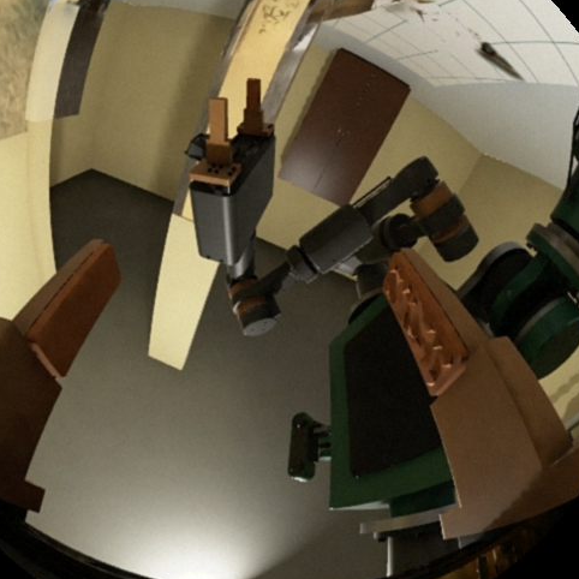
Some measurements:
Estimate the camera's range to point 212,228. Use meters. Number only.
0.235
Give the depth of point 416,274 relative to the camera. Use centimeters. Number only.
5.7
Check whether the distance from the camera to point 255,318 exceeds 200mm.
Yes.
